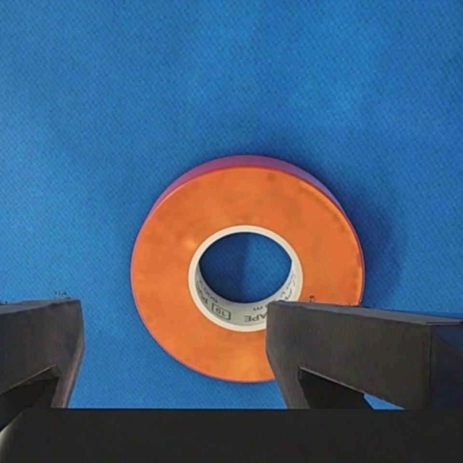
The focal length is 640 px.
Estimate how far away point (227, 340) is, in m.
0.211
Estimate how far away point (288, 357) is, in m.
0.129
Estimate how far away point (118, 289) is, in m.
0.232
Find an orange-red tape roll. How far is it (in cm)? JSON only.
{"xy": [244, 185], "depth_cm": 19.5}
